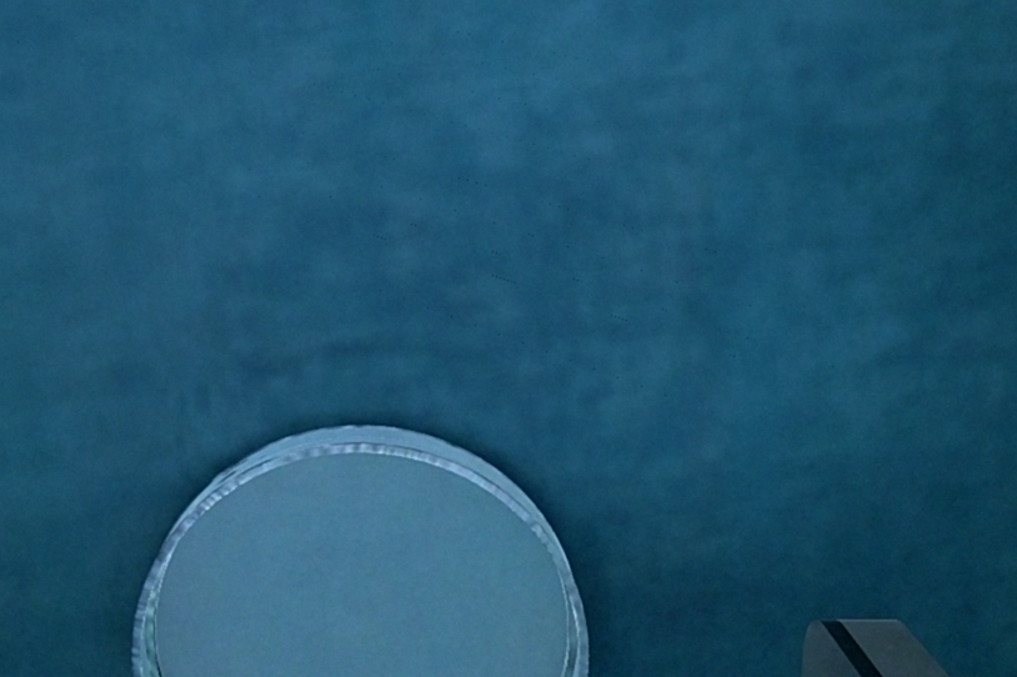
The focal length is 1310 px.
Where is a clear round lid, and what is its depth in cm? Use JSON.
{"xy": [371, 558], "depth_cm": 17.9}
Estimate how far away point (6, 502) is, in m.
0.178
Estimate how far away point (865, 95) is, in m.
0.168
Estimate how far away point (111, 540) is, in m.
0.179
